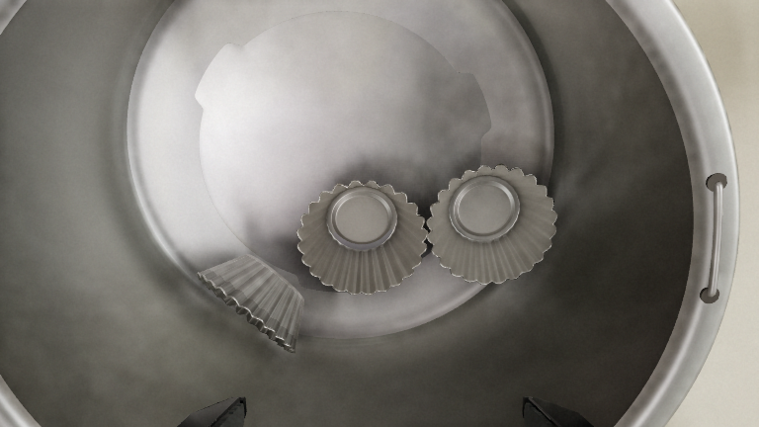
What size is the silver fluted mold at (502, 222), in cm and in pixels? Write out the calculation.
Real span ~ 5.2 cm
Edges: (428, 227), (556, 219)
Span in the image = sqrt((556 - 428)**2 + (227 - 219)**2) = 128 px
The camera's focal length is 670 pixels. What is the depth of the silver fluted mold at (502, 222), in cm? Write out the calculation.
Depth = focal length * real span / span in the image = 670 * 5.2 / 128 = 27.2 cm
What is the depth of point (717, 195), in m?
0.165
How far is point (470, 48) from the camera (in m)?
0.267
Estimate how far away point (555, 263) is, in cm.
26.9
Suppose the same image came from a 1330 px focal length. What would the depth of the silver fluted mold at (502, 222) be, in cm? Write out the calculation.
Depth = focal length * real span / span in the image = 1330 * 5.2 / 128 = 54.0 cm
